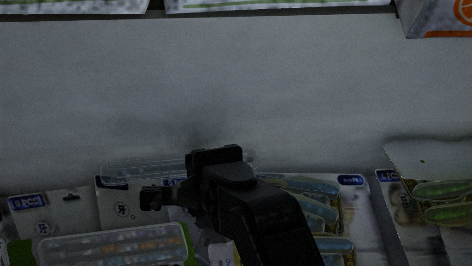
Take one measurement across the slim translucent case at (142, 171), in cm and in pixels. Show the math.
True size ≈ 3.1 cm
Endpoints: (141, 158), (144, 182)
Apparent size = √((144 − 141)² + (182 − 158)²) = 24 px
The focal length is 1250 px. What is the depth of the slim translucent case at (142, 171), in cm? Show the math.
Depth = focal length × true size ÷ apparent size = 1250 × 3.1 ÷ 24 = 161.5 cm
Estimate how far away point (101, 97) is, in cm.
150.0
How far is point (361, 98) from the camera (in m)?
1.618
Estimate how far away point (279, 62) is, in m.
1.499
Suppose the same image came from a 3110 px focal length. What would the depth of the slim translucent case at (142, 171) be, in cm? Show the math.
Depth = focal length × true size ÷ apparent size = 3110 × 3.1 ÷ 24 = 401.7 cm
